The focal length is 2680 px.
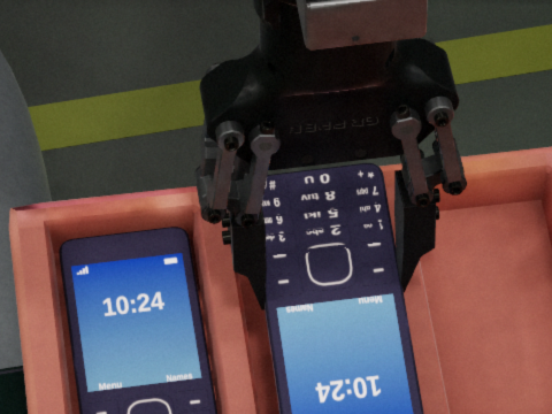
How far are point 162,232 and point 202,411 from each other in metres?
0.086

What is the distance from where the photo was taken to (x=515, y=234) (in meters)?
1.141

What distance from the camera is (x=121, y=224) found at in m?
1.120

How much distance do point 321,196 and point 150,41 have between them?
1.049 metres

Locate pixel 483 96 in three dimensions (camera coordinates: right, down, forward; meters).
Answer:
(0.162, -0.087, 2.092)

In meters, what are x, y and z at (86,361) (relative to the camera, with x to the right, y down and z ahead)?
(-0.077, 0.063, 1.088)

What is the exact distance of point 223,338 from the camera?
3.562ft

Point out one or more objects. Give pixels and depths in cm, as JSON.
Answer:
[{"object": "purple-blue phone", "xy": [120, 373], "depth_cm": 108.6}]

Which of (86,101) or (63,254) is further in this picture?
(86,101)

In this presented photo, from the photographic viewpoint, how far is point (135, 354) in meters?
1.091

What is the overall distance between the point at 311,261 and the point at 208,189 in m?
0.080

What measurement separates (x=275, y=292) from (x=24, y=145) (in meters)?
0.742

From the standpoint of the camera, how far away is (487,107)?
2.087m

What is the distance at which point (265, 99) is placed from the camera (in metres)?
0.965

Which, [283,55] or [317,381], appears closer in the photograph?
[283,55]

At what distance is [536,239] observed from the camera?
3.739ft

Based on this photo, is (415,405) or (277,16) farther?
(415,405)

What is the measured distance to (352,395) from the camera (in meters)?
1.039
